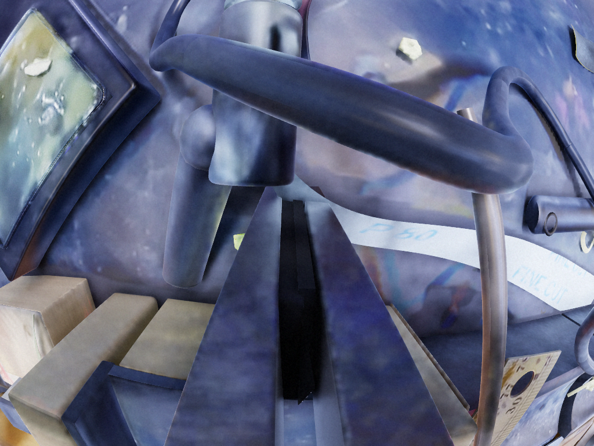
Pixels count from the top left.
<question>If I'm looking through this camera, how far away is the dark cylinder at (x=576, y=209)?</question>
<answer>8.0 centimetres.</answer>
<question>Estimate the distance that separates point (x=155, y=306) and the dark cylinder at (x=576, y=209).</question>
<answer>16.8 centimetres.</answer>
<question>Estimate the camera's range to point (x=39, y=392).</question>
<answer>3.3 centimetres.</answer>
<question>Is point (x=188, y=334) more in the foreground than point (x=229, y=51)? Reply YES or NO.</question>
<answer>NO.</answer>
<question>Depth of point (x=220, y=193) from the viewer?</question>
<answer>5.1 centimetres.</answer>
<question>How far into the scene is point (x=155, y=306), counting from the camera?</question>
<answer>8.3 centimetres.</answer>
